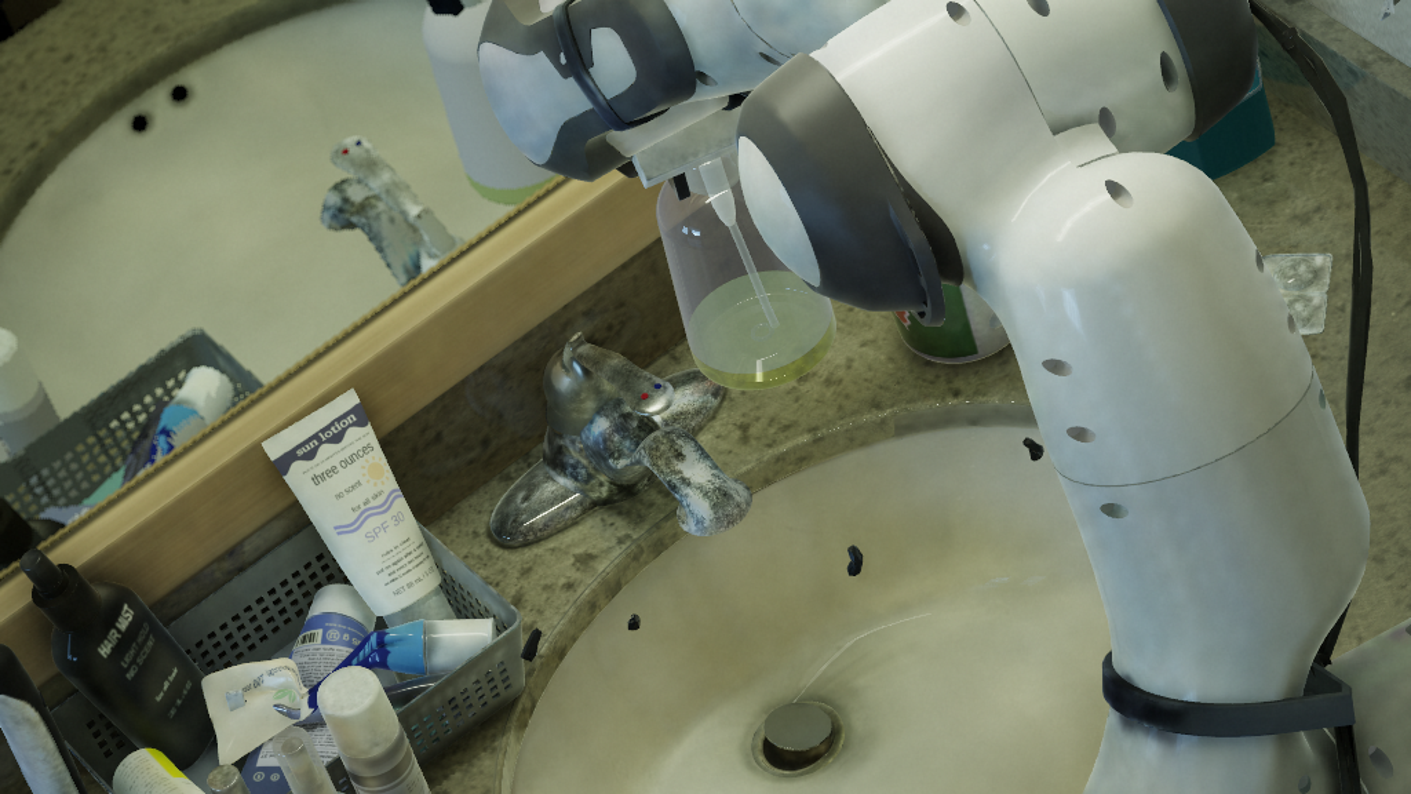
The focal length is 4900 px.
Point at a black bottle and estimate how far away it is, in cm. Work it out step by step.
Position in the image: (117, 666)
Edges: (103, 713), (175, 641)
Size in pixels = √((175 − 103)² + (713 − 641)²) = 102 px
Physical size ≈ 5.5 cm
Distance from the camera = focal length × physical size ÷ size in pixels = 4900 × 5.5 ÷ 102 = 264.2 cm
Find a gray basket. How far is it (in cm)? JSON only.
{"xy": [505, 687], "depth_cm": 267.5}
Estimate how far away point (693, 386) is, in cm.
278.4
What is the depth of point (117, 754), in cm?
270.0
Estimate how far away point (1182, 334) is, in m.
1.874
